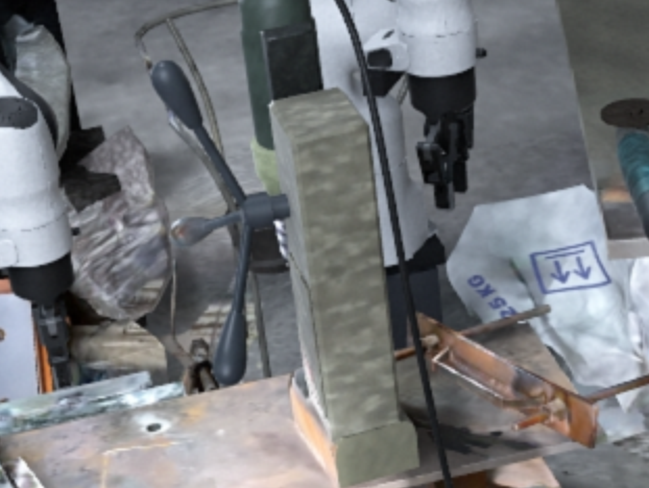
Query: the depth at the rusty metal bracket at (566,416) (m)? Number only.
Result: 1.77
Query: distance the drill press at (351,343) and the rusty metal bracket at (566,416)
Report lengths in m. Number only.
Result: 0.26
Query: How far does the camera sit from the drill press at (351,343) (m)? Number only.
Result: 1.66
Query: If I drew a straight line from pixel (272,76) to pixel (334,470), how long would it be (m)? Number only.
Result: 0.41
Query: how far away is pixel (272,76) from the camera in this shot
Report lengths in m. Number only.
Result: 1.64
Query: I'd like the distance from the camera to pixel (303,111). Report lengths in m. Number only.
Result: 1.61
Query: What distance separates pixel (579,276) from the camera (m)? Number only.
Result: 2.86
